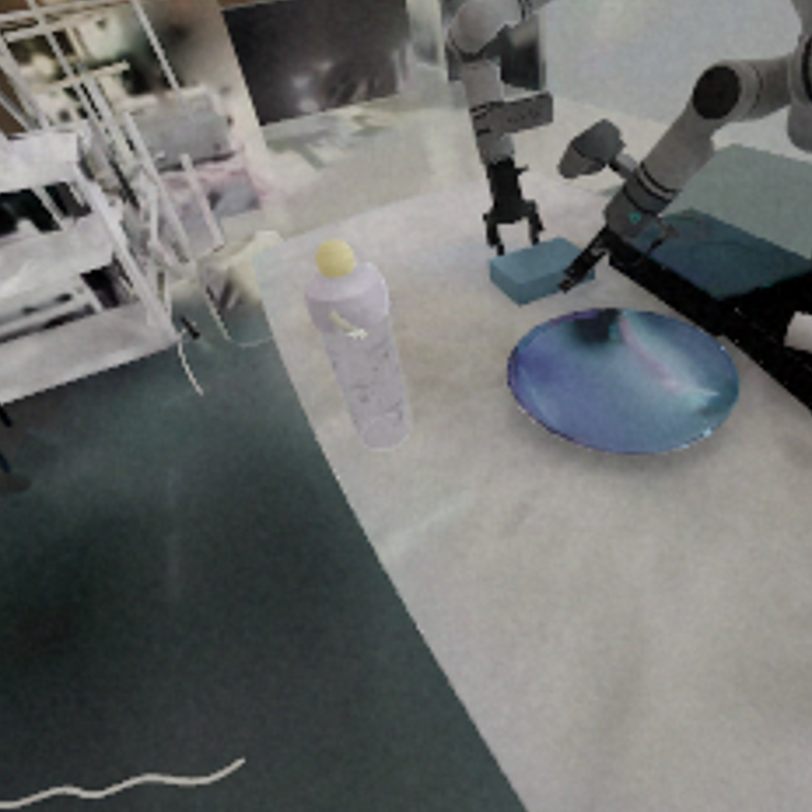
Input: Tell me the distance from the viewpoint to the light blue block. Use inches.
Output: 31.4 inches
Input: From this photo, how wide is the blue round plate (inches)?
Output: 9.9 inches
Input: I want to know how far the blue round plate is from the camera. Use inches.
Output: 24.0 inches
